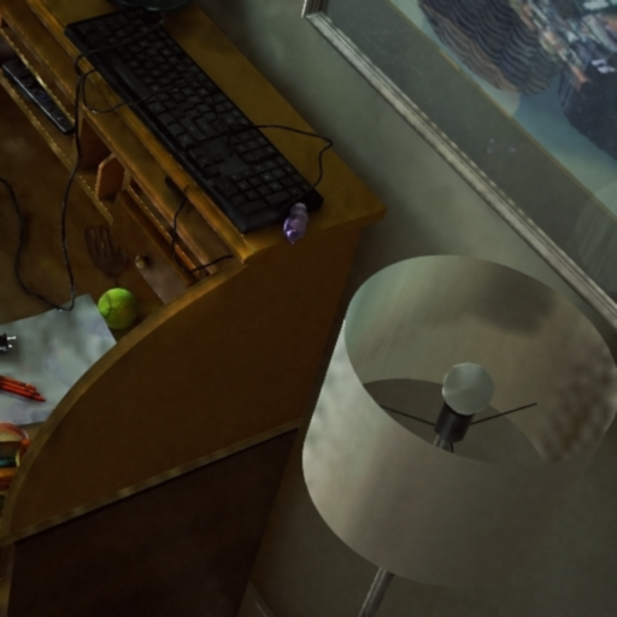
The spot at (419, 294) or the tennis ball at (112, 303): which one is farther away from the camera? Use a full sentence.
Between the spot at (419, 294) and the tennis ball at (112, 303), the object deeper in the scene is the tennis ball at (112, 303).
Tell me the distance from the viewpoint to the spot at (257, 382). Use a full sentence.
The spot at (257, 382) lies at roughly 2.02 m from the camera.
For this photo, is the spot at (281, 178) or the spot at (199, 539) closer to the camera? Use a full sentence.
Between the spot at (281, 178) and the spot at (199, 539), the one closer to the camera is the spot at (281, 178).
Measure the straight-line distance from the spot at (88, 9) to the tennis ball at (112, 303). Use a full sentence.
The Euclidean distance from the spot at (88, 9) to the tennis ball at (112, 303) measures 0.44 m.
Please tell me the depth of the spot at (522, 215) as seen from the camera. Use a full sentence.
From where the picture was taken, the spot at (522, 215) is about 1.72 m away.
If I'm looking through this camera, how far away is the spot at (88, 148)? Tell me briefly.
The spot at (88, 148) is at a depth of 2.20 m.
Checking: how far is the spot at (522, 215) from the spot at (419, 294)? Use a full sentence.
The distance separating the spot at (522, 215) and the spot at (419, 294) is roughly 0.16 m.
How far is it from the spot at (199, 539) over to the spot at (88, 148)? Use a full sentence.
distance from the spot at (199, 539) to the spot at (88, 148) is roughly 0.64 m
